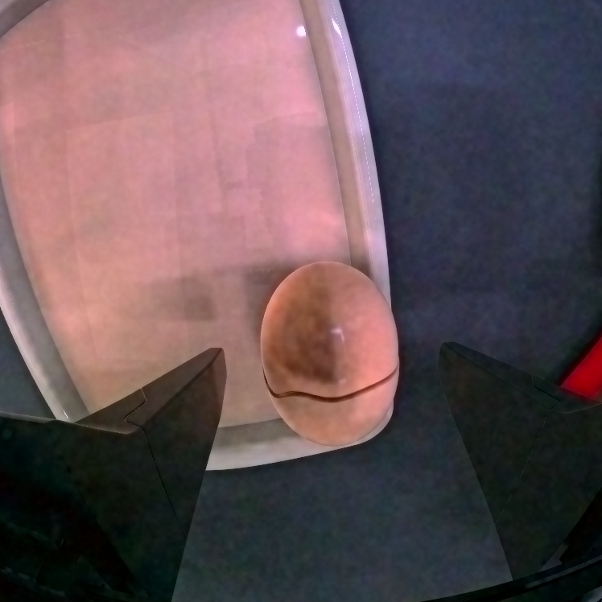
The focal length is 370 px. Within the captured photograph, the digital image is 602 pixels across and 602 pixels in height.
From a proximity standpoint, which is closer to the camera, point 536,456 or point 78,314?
point 536,456

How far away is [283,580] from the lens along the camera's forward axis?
203mm

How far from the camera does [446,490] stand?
0.553 ft

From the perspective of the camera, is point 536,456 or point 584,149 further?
point 584,149

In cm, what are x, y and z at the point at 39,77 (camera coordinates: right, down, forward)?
(-9.6, -8.6, 9.4)

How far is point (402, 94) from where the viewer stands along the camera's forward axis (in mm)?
105

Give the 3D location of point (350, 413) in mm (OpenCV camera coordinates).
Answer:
(13, 30, 93)

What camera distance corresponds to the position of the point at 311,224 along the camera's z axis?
11.8cm

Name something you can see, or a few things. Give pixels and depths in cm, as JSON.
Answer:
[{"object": "egg", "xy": [311, 329], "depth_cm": 8.9}]

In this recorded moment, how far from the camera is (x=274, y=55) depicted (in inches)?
3.85

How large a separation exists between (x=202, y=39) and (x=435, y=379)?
15.4cm

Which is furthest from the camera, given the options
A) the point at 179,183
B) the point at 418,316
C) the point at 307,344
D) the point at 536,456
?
the point at 418,316

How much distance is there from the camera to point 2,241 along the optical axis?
110mm

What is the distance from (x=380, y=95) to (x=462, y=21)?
45 mm

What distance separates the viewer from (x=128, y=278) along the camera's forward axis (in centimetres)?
12.3

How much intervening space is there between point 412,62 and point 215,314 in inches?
4.41

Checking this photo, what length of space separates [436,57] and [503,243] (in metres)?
0.07

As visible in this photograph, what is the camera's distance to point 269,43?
0.10 m
